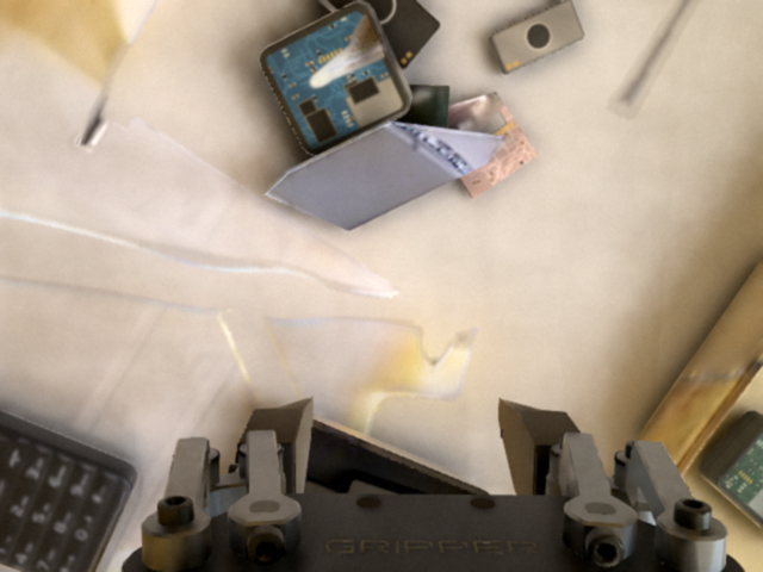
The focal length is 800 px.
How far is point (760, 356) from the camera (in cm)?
27.2
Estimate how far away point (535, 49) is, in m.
0.281
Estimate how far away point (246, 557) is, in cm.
11.8
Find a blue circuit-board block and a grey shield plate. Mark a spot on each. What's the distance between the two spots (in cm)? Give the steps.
Blue circuit-board block: at (337, 62), depth ~ 25.6 cm
Grey shield plate: at (420, 153), depth ~ 27.1 cm
Offset across the image ~ 3.8 cm
Depth offset = 27.1 - 25.6 = 1.5 cm
Distance = sqrt(offset across the image**2 + depth offset**2) = sqrt(3.8**2 + 1.5**2) = 4.1 cm
